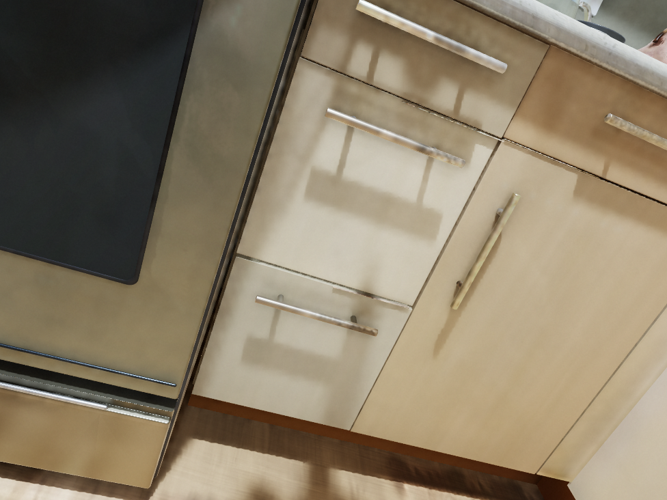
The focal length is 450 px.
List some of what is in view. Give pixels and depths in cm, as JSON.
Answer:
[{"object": "counter drawer", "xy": [628, 150], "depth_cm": 64.6}]

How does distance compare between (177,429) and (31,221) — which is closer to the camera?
(31,221)

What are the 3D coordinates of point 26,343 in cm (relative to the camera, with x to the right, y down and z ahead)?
(-39.5, 12.1, 58.4)

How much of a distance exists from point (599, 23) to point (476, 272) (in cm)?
84.6

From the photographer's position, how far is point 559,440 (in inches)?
34.94

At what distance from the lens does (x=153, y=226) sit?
20.71 inches

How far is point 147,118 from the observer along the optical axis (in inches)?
18.70

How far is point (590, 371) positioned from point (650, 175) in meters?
0.366

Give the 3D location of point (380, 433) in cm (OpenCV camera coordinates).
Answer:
(8.8, 34.6, 85.0)

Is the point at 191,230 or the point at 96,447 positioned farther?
the point at 96,447

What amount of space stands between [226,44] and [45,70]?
181 millimetres

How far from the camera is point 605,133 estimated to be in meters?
0.633

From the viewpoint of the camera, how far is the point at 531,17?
53.7 centimetres

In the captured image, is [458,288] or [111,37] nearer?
[111,37]

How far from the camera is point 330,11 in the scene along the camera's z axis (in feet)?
1.796

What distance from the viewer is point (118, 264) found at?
0.543 meters

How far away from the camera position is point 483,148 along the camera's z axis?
0.634 m

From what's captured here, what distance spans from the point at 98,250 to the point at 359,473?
694 mm
